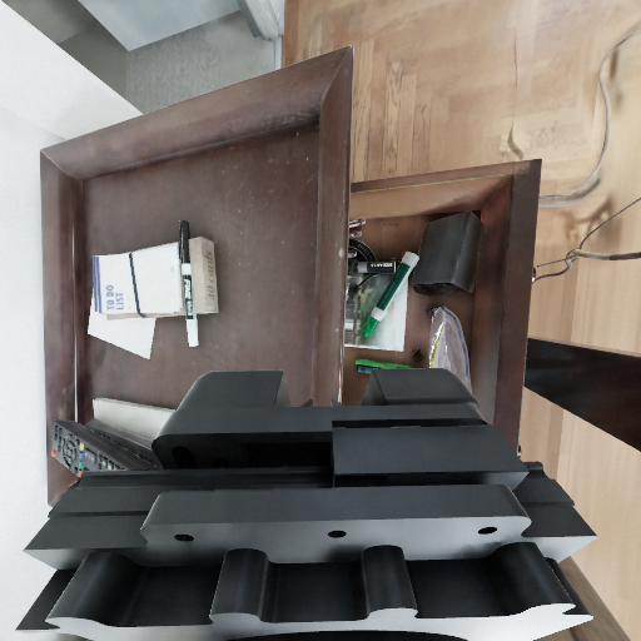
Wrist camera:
Question: Quick check: fingertips to the cream booklet at (109, 412), along the approach axis, how far?
Answer: 10.0 cm

Question: The gripper needs to line up with the notepad at (160, 293); what side-to-side move does that take?
Answer: 17.7 cm left

Question: To aim the TCP right at the dark case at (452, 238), is that up or down in the image?
Answer: up

Question: How far away along the pointing direction is the photo booklet at (377, 284) from the gripper fingertips?
Answer: 17.7 cm

Question: In the robot's wrist image, does the tool tip move up or down to aim at the photo booklet at (377, 284)?
Answer: up

